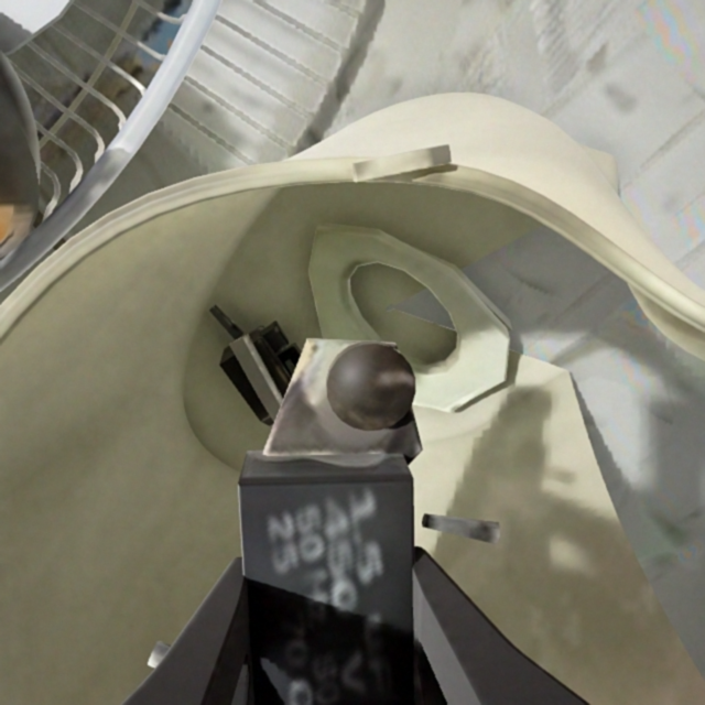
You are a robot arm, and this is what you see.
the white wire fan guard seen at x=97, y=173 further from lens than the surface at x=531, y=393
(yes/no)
No.
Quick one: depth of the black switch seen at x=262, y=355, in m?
Roughly 0.233 meters from the viewpoint.
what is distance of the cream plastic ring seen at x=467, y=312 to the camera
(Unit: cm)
The cream plastic ring seen at x=467, y=312 sits about 23.6 centimeters away.
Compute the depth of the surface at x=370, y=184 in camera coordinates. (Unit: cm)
I'd estimate 24.7 centimeters.
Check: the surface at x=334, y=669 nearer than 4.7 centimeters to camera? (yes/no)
No.
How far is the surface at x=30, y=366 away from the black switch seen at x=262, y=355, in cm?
~12.2 centimeters
